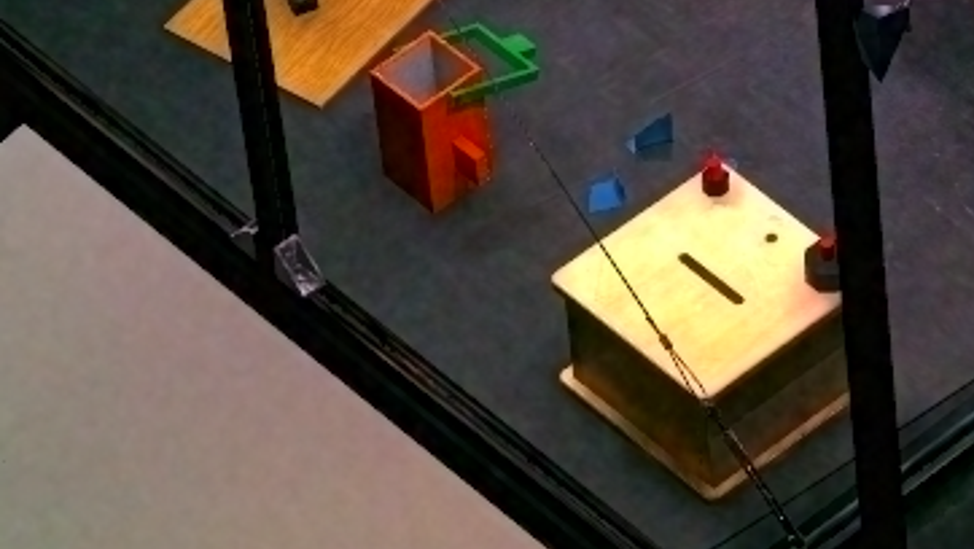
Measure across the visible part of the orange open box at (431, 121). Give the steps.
Physical span ≈ 12.4 cm
Edge pixels: (399, 188), (479, 24)
Apparent span = √((479 − 399)² + (188 − 24)²) = 182 px
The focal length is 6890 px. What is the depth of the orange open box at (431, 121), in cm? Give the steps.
Distance = focal length × physical span ÷ apparent span = 6890 × 12.4 ÷ 182 = 469.4 cm
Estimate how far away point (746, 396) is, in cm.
444.5
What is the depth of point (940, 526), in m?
4.462
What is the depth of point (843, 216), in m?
3.976
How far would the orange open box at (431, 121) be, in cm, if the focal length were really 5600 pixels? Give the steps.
Distance = focal length × physical span ÷ apparent span = 5600 × 12.4 ÷ 182 = 381.5 cm
